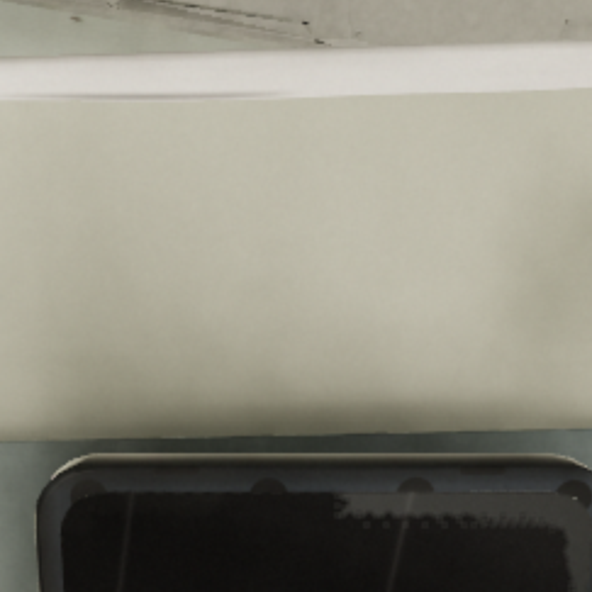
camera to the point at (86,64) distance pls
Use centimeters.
11.0 centimeters
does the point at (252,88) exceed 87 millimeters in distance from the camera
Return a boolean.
True
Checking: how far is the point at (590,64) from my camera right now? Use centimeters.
11.7 centimeters
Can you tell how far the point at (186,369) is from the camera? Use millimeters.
115 millimeters
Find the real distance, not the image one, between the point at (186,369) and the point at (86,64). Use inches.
1.9 inches
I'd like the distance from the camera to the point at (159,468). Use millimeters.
85 millimeters
